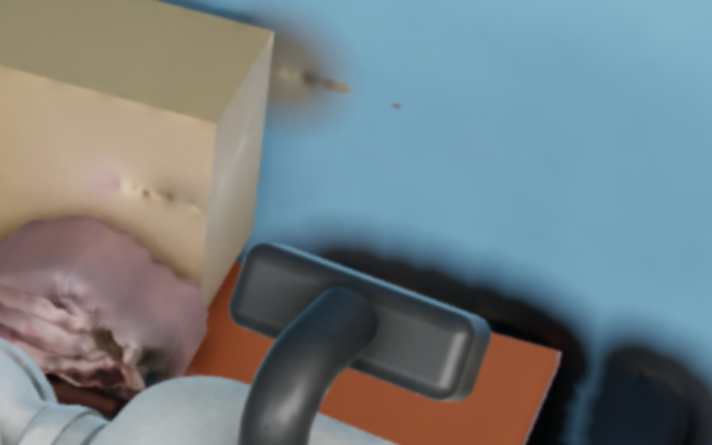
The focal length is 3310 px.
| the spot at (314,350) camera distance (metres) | 1.55 |
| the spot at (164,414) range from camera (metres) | 1.63 |
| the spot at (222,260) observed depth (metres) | 2.42 |
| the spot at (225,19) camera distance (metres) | 2.39 |
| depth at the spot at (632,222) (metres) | 2.43 |
